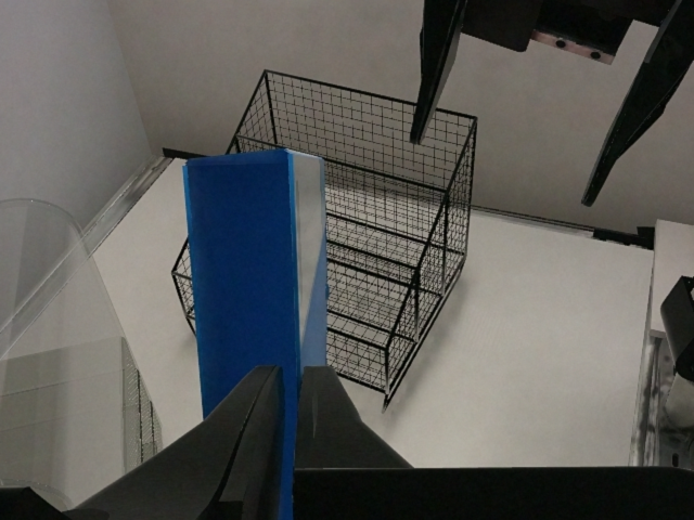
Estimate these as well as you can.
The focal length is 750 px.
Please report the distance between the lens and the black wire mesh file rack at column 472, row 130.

That's 76 centimetres.

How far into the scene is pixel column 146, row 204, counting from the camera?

107 centimetres.

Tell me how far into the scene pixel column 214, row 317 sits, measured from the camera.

15 centimetres from the camera.

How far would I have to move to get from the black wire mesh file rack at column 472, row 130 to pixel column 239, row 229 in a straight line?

My estimate is 59 centimetres.

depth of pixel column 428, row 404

It's roughly 80 centimetres from the lens.

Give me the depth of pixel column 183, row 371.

Around 85 centimetres.

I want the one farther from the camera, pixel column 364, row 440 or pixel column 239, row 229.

The farther one is pixel column 239, row 229.

